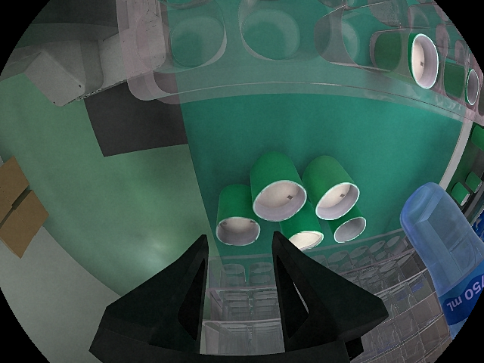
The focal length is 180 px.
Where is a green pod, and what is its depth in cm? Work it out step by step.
Pixel: (288, 191)
Edge pixels: (260, 157), (287, 218)
Span in the image = sqrt((287 - 260)^2 + (218 - 157)^2) = 67 px
True span: about 4.1 cm
Distance = focal length * true span / span in the image = 180 * 4.1 / 67 = 11.0 cm
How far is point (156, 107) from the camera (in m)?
0.78
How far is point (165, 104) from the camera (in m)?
0.78
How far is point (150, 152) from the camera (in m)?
0.93
